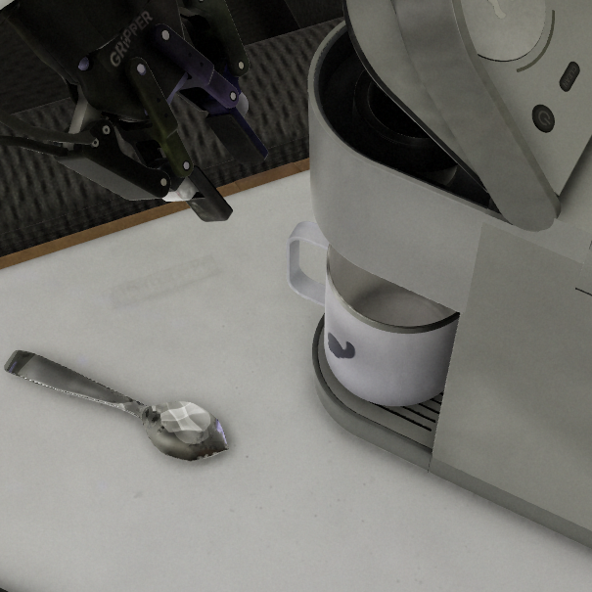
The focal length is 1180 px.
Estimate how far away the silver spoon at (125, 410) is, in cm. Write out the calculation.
Physical size ≈ 15.5 cm
Endpoints: (6, 371), (227, 445)
Apparent size = √((227 - 6)² + (445 - 371)²) = 233 px
Distance = focal length × physical size / apparent size = 1180 × 15.5 / 233 = 78.5 cm
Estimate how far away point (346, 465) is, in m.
0.735
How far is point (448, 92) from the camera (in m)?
0.442
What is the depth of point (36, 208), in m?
0.909
